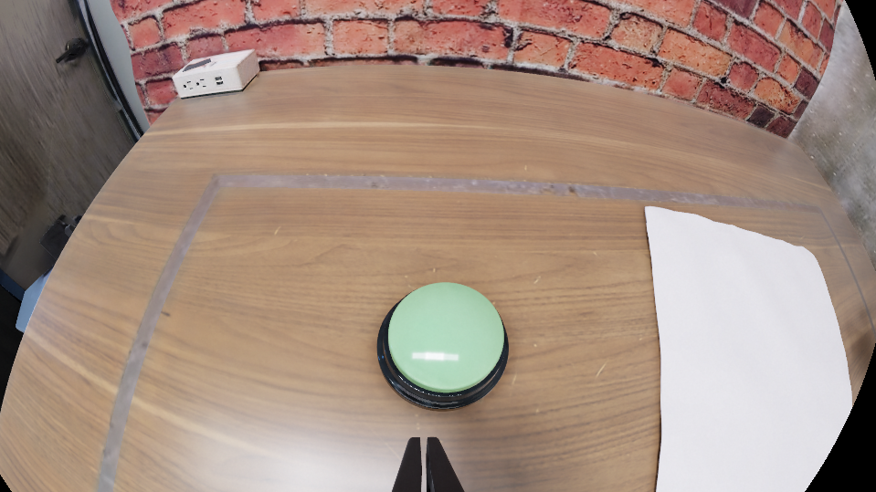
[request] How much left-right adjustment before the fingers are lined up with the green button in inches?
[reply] Right by 0.6 inches.
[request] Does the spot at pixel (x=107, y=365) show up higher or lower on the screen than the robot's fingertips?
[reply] Higher.
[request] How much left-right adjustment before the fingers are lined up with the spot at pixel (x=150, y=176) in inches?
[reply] Left by 13.2 inches.
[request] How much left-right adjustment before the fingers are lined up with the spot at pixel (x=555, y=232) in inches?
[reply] Right by 5.0 inches.
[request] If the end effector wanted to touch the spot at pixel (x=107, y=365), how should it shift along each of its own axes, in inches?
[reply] Left by 10.5 inches, then down by 3.3 inches, then forward by 2.9 inches.
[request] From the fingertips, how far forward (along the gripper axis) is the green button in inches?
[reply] ~3.2 inches.
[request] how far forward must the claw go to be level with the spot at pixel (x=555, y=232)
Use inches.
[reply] ~7.8 inches.
